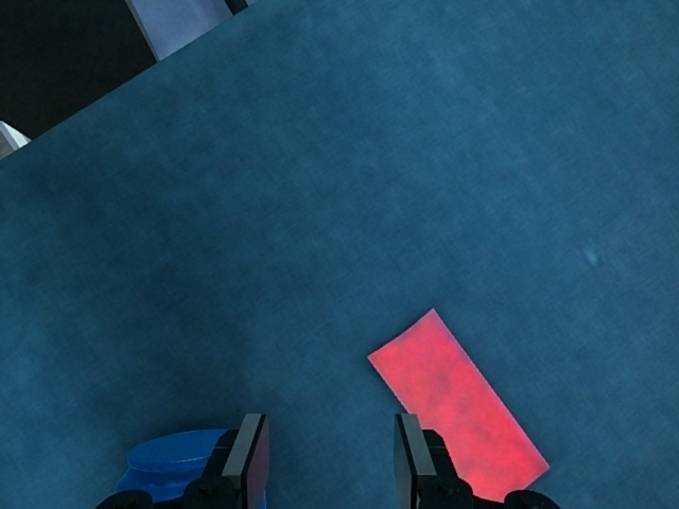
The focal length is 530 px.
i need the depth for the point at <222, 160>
29.5 cm
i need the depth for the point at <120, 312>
28.2 cm
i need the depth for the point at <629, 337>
31.1 cm
